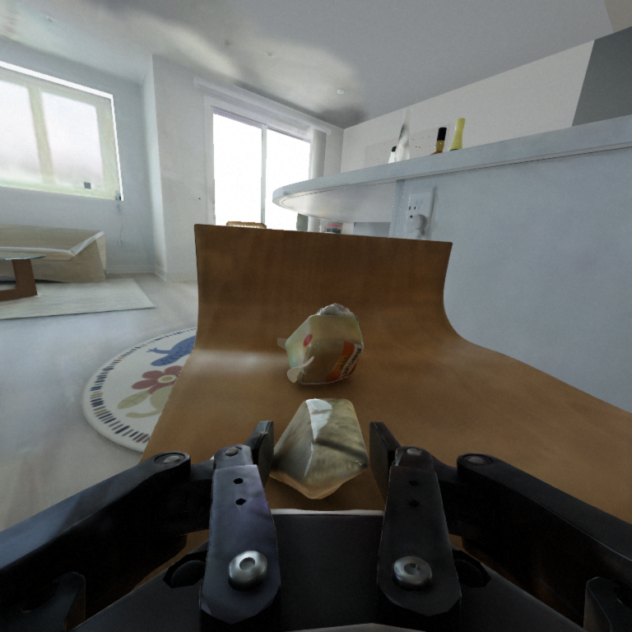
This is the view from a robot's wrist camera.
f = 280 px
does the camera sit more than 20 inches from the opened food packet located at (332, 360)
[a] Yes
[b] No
b
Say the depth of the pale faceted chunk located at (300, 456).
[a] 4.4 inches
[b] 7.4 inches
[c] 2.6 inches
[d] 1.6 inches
a
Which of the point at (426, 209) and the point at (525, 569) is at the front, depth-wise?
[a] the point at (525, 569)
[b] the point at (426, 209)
a
